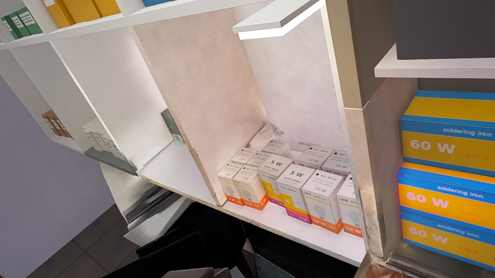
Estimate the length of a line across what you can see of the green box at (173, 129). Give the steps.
True size ≈ 13.1 cm
Opposite edges: (164, 110), (179, 141)
Size in the image = √((179 - 164)² + (141 - 110)²) = 34 px
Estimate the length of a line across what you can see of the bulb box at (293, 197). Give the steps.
True size ≈ 12.3 cm
Opposite edges: (292, 217), (296, 164)
Size in the image = √((296 - 292)² + (217 - 164)²) = 53 px
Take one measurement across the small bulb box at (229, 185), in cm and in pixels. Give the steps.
True size ≈ 10.7 cm
Opposite edges: (229, 162), (230, 202)
Size in the image = √((230 - 229)² + (202 - 162)²) = 40 px
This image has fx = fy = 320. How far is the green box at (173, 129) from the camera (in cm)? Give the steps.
Depth = focal length · true size / size in the image = 320 · 13.1 / 34 = 123.3 cm
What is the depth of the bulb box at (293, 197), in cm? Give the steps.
Depth = focal length · true size / size in the image = 320 · 12.3 / 53 = 74.3 cm
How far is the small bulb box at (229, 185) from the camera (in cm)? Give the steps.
Depth = focal length · true size / size in the image = 320 · 10.7 / 40 = 85.6 cm
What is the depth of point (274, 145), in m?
0.82
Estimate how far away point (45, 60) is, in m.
1.27
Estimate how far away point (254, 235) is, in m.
1.26
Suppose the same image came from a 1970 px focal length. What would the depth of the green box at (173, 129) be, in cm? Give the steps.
Depth = focal length · true size / size in the image = 1970 · 13.1 / 34 = 759.0 cm
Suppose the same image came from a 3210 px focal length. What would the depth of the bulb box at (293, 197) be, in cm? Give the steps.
Depth = focal length · true size / size in the image = 3210 · 12.3 / 53 = 745.0 cm
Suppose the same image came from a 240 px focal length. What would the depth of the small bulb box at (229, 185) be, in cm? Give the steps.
Depth = focal length · true size / size in the image = 240 · 10.7 / 40 = 64.2 cm
